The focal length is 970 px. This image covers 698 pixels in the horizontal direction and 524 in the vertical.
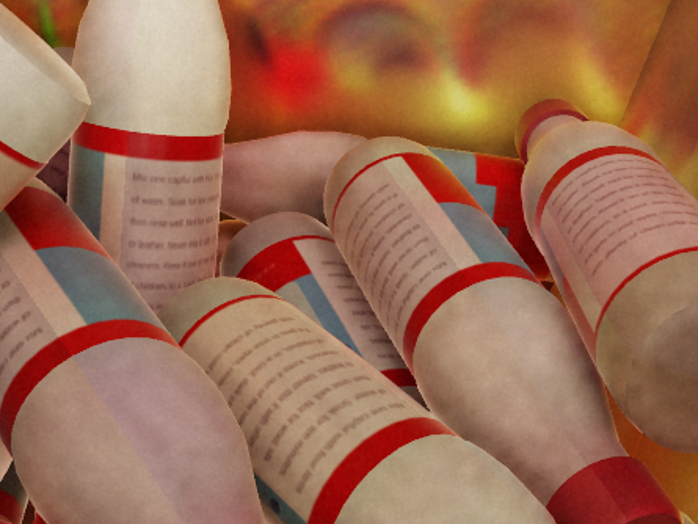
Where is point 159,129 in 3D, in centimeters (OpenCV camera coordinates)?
(-4.7, -3.3, 25.2)

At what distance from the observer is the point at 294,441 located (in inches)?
7.57

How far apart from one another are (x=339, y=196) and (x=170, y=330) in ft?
0.231

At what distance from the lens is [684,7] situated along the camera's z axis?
0.886 feet

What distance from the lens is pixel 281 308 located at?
22.9 cm

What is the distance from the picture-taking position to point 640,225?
202 millimetres

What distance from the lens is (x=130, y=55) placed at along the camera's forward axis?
0.247 metres

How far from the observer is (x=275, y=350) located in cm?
21.1

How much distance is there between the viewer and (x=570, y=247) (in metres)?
0.219

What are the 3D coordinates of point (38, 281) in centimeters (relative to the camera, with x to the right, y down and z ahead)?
(-6.4, 0.4, 20.9)

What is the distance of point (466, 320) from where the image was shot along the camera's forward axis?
21.5 centimetres

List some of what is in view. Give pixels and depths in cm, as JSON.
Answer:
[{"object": "white bottle", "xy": [595, 200], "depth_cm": 22.1}]
